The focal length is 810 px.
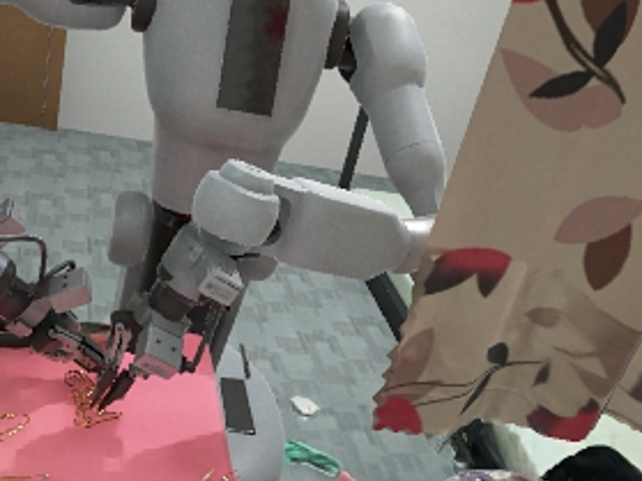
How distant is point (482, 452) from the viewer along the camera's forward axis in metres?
2.039

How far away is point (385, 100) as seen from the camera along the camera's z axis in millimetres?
1185

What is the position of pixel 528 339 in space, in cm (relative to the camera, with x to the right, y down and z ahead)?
(23.7, 11.4, 93.0)

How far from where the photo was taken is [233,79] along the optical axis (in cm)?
111.9

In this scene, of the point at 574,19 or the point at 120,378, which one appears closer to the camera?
the point at 574,19

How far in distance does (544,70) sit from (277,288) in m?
2.003

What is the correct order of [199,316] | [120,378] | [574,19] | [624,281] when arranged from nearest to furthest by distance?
[574,19], [624,281], [120,378], [199,316]

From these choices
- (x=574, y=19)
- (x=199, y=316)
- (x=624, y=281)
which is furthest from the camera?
(x=199, y=316)

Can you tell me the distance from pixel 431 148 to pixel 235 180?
0.379 meters

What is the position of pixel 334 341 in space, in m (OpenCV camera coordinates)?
(0.042, 0.311, 2.483)

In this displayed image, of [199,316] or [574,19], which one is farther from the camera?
[199,316]

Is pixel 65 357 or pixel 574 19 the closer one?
pixel 574 19

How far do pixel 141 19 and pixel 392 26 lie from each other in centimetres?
35.5

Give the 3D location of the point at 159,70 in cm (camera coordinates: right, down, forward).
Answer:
(-22.1, -23.2, 112.9)

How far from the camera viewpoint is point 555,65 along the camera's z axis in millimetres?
739

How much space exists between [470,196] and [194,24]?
0.508 m

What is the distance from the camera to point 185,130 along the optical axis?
115.0 centimetres

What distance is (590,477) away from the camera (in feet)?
5.237

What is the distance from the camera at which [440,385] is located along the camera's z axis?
901 mm

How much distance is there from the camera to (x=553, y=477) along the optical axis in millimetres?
1679

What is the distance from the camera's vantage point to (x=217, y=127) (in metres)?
1.139

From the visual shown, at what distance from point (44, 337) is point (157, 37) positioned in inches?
17.27

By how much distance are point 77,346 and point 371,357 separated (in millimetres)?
1558
